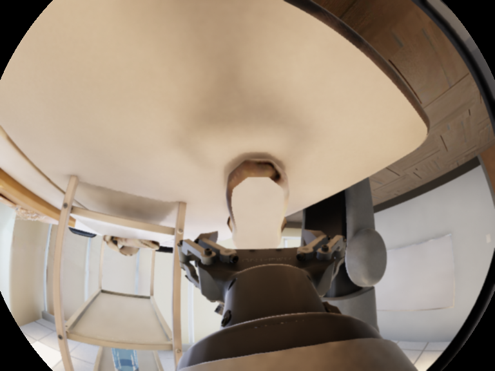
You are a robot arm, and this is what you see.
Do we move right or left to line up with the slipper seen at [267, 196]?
Relative to the gripper, the slipper seen at [267, 196] is on the right.

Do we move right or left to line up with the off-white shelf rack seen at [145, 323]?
Relative to the gripper, the off-white shelf rack seen at [145, 323] is on the left.

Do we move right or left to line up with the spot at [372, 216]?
Relative to the gripper, the spot at [372, 216] is on the right.

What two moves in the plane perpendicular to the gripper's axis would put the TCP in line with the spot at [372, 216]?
The sideways and vertical offset from the gripper's axis to the spot at [372, 216] is 12.8 in right and 1.7 in down.

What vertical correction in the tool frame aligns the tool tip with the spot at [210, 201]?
In the end effector's frame, the vertical correction needed to align with the spot at [210, 201] is 0.6 in up.

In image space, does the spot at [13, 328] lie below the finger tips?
Yes.

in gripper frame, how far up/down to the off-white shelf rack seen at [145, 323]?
The up/down offset of the off-white shelf rack seen at [145, 323] from the tool axis, in the tool frame, is 12.8 in down.

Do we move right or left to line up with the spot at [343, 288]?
Relative to the gripper, the spot at [343, 288] is on the right.

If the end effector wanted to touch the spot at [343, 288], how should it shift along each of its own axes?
In the tool frame, the offset from the fingertips to the spot at [343, 288] is 8.4 in right, 7.9 in down and 4.8 in forward.

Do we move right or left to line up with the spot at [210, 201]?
Relative to the gripper, the spot at [210, 201] is on the left.

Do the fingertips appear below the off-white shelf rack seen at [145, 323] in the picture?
No.

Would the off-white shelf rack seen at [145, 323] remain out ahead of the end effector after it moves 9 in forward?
no

